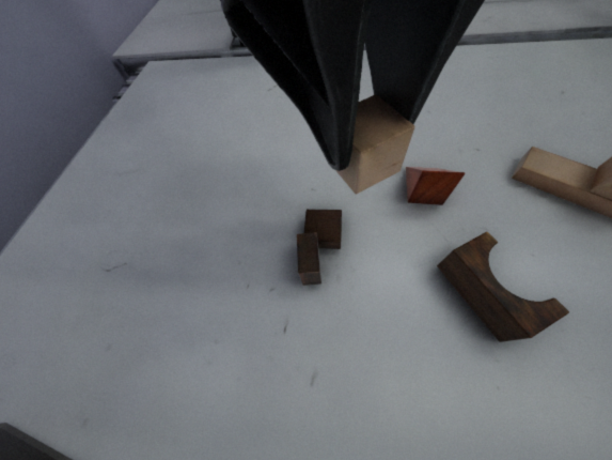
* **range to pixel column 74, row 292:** 20.7cm
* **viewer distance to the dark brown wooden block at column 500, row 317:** 14.7cm
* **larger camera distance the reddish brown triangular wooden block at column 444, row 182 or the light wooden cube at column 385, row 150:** the reddish brown triangular wooden block
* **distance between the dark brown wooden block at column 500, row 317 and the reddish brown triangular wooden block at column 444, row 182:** 9.8cm
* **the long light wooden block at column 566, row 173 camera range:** 19.7cm
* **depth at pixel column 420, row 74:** 9.4cm
